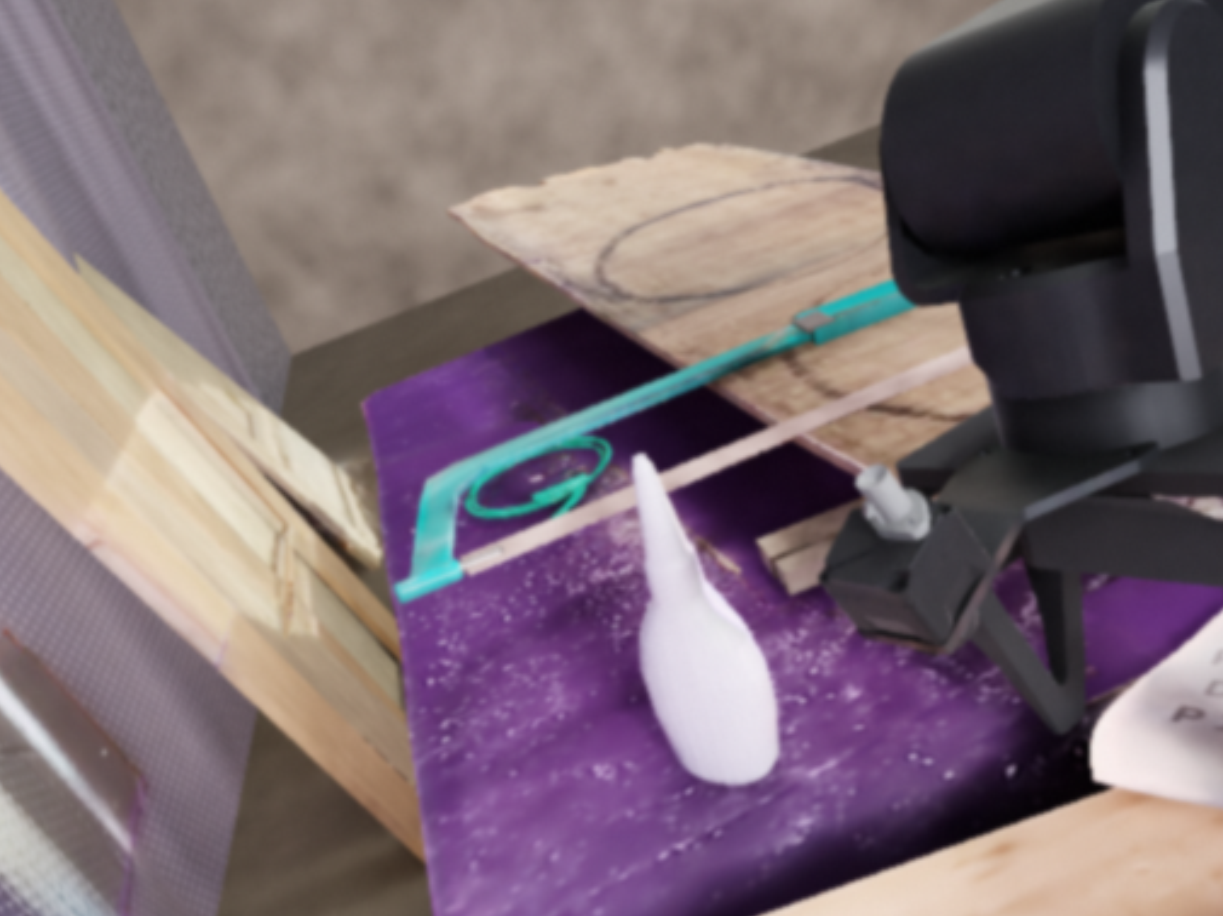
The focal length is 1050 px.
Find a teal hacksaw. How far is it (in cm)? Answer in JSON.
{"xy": [434, 568], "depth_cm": 40.1}
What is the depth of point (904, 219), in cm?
27.8
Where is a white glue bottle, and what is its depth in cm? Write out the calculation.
Location: (693, 694)
Opposite edges: (639, 663), (745, 627)
Size in the image = √((745 − 639)² + (663 − 627)²) = 112 px
Physical size ≈ 4.0 cm
Depth = focal length × physical size / size in the image = 1050 × 4.0 / 112 = 37.5 cm
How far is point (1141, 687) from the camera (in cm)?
33.7
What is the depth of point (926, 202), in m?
0.27
